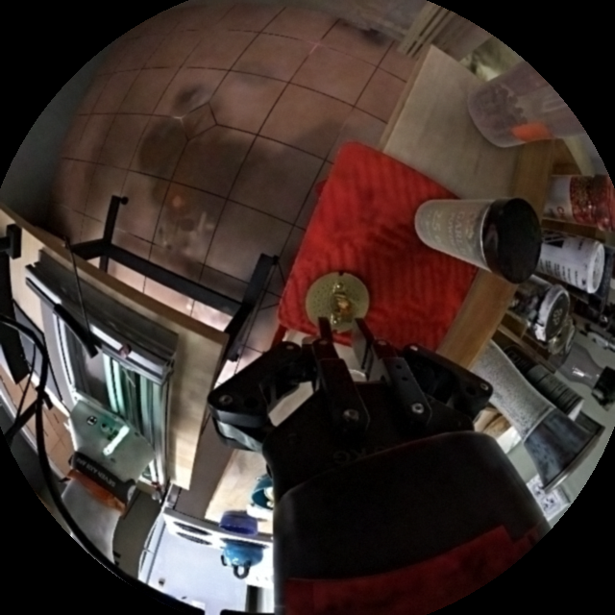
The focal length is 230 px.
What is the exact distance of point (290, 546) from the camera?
0.091 ft

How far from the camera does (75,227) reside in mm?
925

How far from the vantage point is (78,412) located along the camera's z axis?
0.797ft

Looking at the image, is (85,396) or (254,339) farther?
(254,339)

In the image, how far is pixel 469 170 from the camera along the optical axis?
0.526 feet

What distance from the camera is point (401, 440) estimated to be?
64 millimetres

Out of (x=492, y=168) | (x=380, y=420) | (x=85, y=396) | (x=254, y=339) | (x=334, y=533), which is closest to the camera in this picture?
(x=334, y=533)

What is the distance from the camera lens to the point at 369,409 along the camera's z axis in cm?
8.0

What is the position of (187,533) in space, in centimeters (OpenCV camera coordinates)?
(-64.1, 121.3, 65.3)

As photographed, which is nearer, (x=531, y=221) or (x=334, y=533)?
(x=334, y=533)

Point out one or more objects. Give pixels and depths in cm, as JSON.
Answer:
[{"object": "white salt canister", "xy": [551, 261], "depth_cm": 12.3}]

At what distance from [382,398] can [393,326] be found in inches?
5.59

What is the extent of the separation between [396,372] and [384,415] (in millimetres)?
23

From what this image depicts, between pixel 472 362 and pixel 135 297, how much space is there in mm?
429

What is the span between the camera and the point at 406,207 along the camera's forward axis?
0.174m

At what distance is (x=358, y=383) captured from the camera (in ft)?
0.311

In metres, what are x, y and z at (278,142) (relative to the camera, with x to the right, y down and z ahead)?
(-0.139, -0.780, 0.874)

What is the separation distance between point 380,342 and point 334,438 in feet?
0.232
